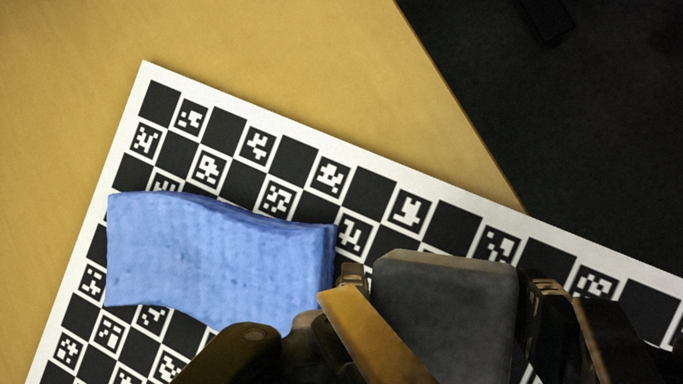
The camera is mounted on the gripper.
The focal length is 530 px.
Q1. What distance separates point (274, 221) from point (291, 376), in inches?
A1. 5.4 in

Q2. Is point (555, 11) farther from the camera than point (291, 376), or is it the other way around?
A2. point (555, 11)

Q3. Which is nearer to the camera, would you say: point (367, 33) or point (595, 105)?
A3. point (367, 33)

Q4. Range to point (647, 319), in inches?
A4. 8.4 in

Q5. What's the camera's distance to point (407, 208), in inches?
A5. 9.5 in

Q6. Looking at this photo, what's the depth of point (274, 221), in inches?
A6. 9.8 in

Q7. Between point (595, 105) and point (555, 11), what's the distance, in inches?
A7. 8.7 in

